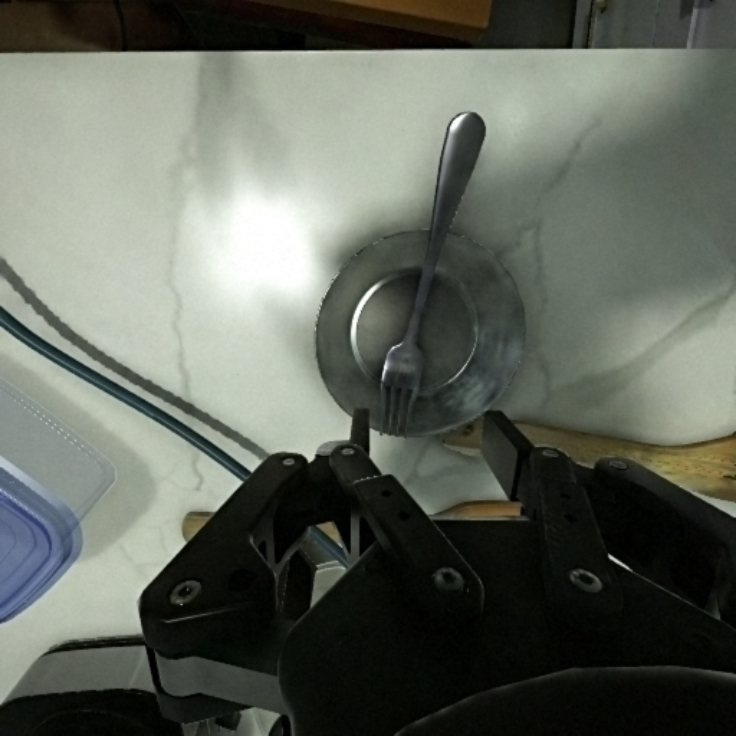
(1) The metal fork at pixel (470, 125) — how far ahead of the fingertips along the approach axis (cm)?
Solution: Approximately 5.5 cm.
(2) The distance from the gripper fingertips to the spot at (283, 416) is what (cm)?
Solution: 13.4 cm from the fingertips.
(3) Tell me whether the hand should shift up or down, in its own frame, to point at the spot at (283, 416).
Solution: The gripper should go down.
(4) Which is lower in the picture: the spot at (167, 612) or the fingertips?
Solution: The spot at (167, 612) is lower in the picture.
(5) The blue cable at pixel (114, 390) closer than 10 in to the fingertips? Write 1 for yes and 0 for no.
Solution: 1
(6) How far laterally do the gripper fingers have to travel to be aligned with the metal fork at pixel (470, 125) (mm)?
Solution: Approximately 25 mm to the right.
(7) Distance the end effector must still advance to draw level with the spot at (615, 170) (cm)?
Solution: Estimated 10.5 cm.
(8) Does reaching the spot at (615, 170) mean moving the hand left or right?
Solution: Right, judging by the image.
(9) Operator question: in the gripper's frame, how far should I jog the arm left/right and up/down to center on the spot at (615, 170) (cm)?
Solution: You'd move 13.3 cm to the right and 12.8 cm up.
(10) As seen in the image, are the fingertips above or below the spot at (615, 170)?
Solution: In the image, the fingertips are below the spot at (615, 170).
